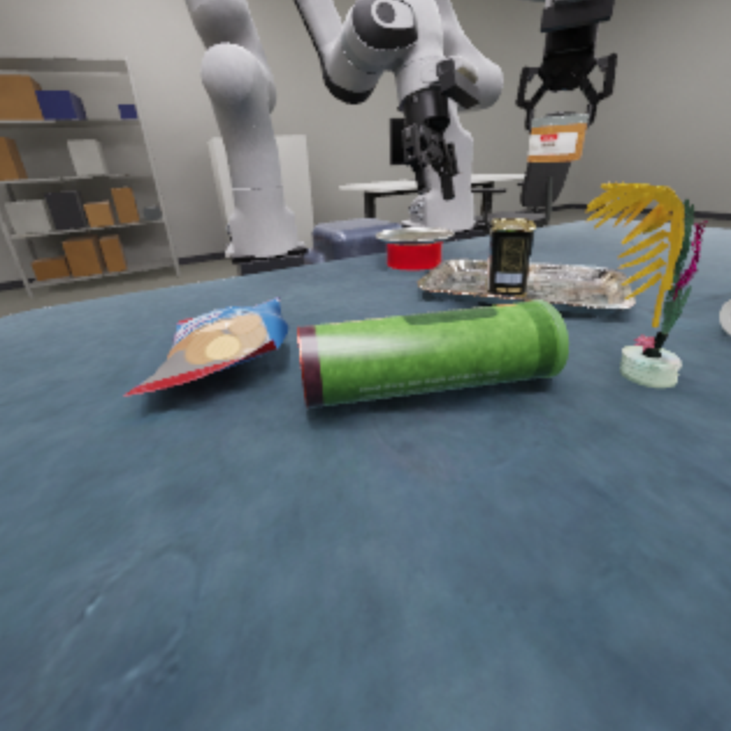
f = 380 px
Distance of the surface at (251, 117) from the lens?
A: 15.3 in
B: 25.8 in
C: 5.4 in
D: 9.1 in
Answer: B
Of the yellow feather ornament @ (641, 367) and the black can @ (514, 261), which one is farther from the camera?
A: the black can
B: the yellow feather ornament
Answer: A
Would you say the green chips can @ (460, 333) lies more than 20 in from where the camera is?
A: No
B: Yes
Answer: A
Let me know the depth of the surface at (395, 52).
A: 43.7 in
B: 87.7 in
C: 10.8 in
D: 21.8 in
Answer: D
Can you estimate how far the black can @ (514, 261) is from the yellow feather ornament @ (641, 367)?
A: 18.5 in
B: 8.5 in
C: 3.9 in
D: 40.2 in
Answer: B
How far is the surface at (411, 256) from where the picture was taken?
A: 25.8 in
B: 16.2 in
C: 10.2 in
D: 6.4 in
Answer: A
Given the surface at (409, 121) and the surface at (268, 242), return the one farther from the camera.
A: the surface at (268, 242)
B: the surface at (409, 121)
Answer: A
Tell me how far into the scene the surface at (256, 152) sits, measured from the camera.
A: 27.7 in
B: 117.0 in
C: 13.5 in
D: 57.0 in
Answer: A
